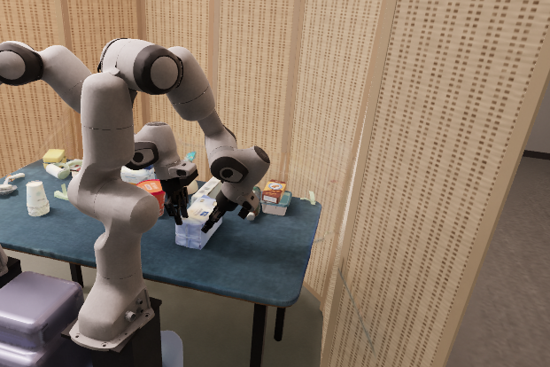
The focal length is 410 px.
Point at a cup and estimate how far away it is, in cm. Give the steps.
Pixel: (34, 198)
Edges: (37, 180), (37, 207)
Apparent size = 207 - 180 = 27 px
Physical size ≈ 9.9 cm
Depth = focal length * physical size / apparent size = 410 * 9.9 / 27 = 150.3 cm
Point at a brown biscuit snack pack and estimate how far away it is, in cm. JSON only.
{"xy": [270, 193], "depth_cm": 166.6}
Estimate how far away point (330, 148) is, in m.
2.064
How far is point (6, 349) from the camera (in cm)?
105.1
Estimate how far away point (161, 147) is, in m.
1.275
